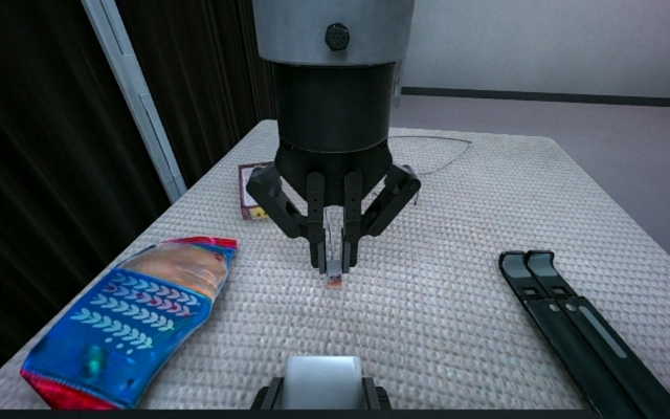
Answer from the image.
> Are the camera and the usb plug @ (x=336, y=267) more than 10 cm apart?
Yes.
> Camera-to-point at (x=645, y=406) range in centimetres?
21.2 cm.
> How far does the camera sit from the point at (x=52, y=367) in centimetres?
21.8 cm.
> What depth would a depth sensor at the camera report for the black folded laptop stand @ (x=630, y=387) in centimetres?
22.2 cm.
